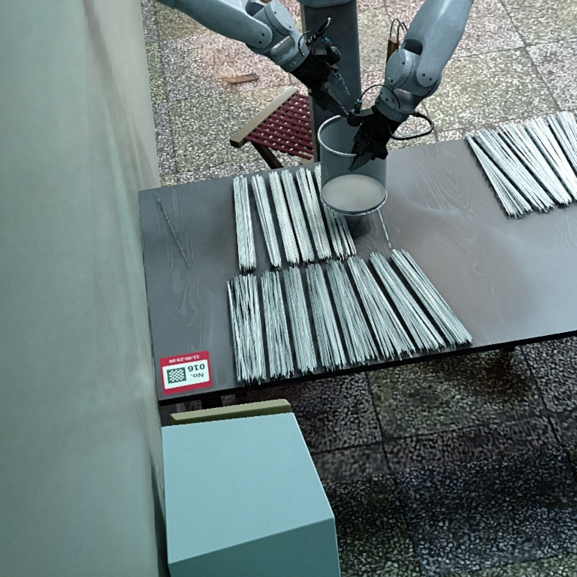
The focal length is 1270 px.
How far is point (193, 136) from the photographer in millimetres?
4044

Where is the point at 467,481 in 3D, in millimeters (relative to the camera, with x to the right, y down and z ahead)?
(411, 442, 2912)

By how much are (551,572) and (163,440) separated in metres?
0.984

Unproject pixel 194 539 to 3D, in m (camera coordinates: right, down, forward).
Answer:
(-0.153, 0.406, 2.053)

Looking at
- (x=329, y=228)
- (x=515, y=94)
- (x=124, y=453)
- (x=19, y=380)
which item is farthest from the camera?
(x=515, y=94)

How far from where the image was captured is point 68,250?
68.99 inches

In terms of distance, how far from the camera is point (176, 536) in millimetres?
2059

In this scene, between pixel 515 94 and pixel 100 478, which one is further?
pixel 515 94

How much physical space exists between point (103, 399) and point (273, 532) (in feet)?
1.359

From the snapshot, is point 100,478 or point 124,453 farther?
point 124,453

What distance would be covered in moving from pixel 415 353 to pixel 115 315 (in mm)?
688

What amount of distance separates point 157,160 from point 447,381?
130.4 cm

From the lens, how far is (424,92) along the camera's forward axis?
255.3 cm

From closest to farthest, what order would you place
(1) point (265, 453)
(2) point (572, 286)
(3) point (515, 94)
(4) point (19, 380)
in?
(4) point (19, 380) < (1) point (265, 453) < (2) point (572, 286) < (3) point (515, 94)

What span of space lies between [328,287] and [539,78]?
171.3cm

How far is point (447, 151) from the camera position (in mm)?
3036

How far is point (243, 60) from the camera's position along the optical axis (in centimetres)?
435.6

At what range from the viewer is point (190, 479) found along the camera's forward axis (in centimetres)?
214.6

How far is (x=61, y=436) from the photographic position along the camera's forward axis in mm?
1425

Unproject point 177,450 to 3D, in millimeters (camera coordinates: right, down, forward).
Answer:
(-192, 280, 2197)

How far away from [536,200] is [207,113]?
157.4 centimetres

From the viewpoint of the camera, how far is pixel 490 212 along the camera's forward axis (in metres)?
2.852

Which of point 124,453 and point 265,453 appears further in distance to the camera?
point 265,453
